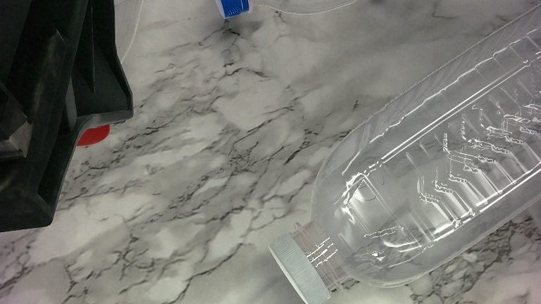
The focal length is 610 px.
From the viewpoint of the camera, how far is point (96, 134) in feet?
0.79

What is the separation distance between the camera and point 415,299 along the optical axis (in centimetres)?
34.3

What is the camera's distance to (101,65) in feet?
0.74

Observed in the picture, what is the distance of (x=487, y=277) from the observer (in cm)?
34.7

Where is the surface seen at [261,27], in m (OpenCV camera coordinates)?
(-0.006, -0.082, 0.402)

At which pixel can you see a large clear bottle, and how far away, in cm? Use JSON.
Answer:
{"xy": [482, 134], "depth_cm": 29.1}

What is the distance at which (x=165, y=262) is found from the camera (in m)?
0.35

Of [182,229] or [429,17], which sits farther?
[429,17]

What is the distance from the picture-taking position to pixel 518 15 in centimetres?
40.2

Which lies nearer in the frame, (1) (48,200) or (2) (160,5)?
(1) (48,200)

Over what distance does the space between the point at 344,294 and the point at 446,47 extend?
172 mm

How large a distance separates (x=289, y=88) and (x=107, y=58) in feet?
0.56

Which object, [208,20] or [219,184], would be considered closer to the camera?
[219,184]

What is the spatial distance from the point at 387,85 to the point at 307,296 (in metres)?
0.15

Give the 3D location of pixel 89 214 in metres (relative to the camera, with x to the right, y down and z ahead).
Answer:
(-0.107, 0.037, 0.362)

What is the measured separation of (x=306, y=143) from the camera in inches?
14.75

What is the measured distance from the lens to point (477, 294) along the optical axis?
34.4 centimetres

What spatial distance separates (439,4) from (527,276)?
0.596ft
